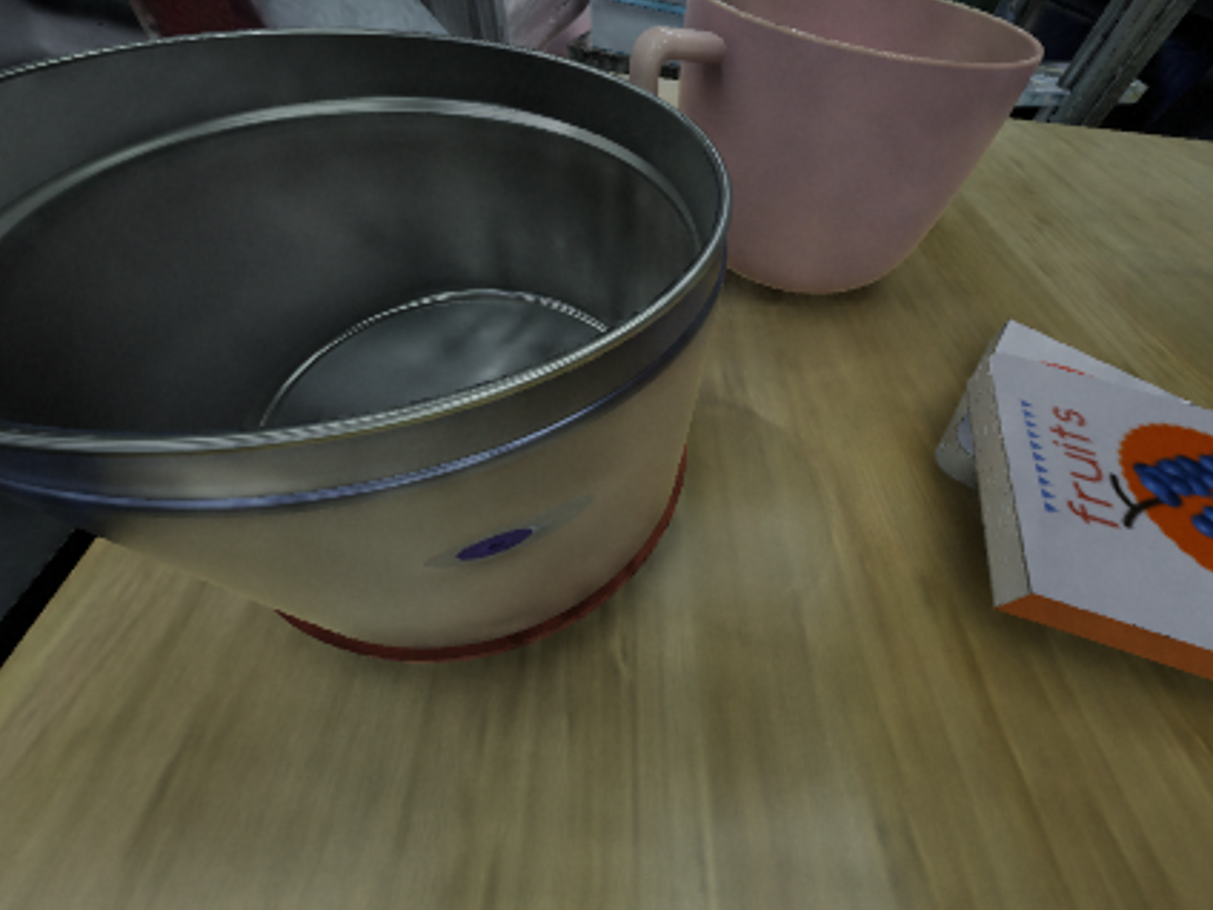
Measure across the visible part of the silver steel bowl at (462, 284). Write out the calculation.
True size ≈ 12.6 cm
Edge pixels: (336, 28), (336, 646)
Size in pixels = 646 - 28 = 618 px
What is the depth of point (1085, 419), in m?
0.14
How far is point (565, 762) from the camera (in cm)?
9.6
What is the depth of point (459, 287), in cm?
13.9
